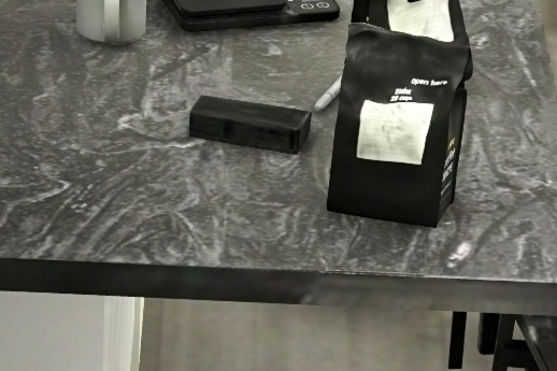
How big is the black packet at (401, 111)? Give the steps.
Actual span ≈ 20.2 cm
Opposite edges: (387, 220), (411, 34)
Apparent span = √((411 − 387)² + (220 − 34)²) = 188 px
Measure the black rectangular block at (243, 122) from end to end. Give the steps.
Actual span ≈ 13.0 cm
Opposite edges: (189, 114), (308, 133)
Apparent span = √((308 − 189)² + (133 − 114)²) = 121 px
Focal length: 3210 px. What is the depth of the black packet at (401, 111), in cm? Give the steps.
Depth = focal length × actual span / apparent span = 3210 × 20.2 / 188 = 344.9 cm
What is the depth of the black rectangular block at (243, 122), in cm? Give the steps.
Depth = focal length × actual span / apparent span = 3210 × 13.0 / 121 = 344.9 cm
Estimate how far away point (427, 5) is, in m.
3.54
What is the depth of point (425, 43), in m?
3.27
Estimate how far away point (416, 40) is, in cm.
326.6
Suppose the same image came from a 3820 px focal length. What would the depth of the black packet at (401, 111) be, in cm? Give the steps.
Depth = focal length × actual span / apparent span = 3820 × 20.2 / 188 = 410.4 cm
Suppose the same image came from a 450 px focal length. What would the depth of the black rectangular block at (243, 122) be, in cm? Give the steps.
Depth = focal length × actual span / apparent span = 450 × 13.0 / 121 = 48.3 cm
